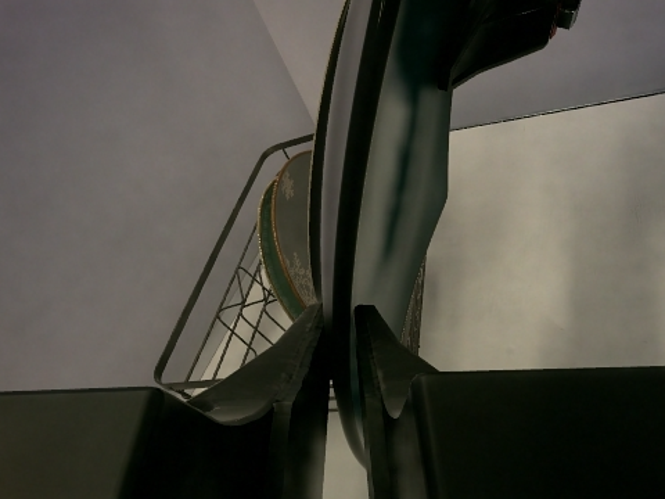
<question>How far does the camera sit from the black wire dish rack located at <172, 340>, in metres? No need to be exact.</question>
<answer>0.52 meters.</answer>
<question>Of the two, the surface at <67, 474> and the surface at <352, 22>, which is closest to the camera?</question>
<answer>The surface at <67, 474>.</answer>
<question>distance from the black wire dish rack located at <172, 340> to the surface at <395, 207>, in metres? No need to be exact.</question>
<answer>0.37 meters.</answer>
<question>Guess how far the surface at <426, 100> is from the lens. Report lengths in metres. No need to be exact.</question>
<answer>0.24 meters.</answer>
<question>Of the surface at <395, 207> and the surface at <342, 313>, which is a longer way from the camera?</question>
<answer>The surface at <395, 207>.</answer>
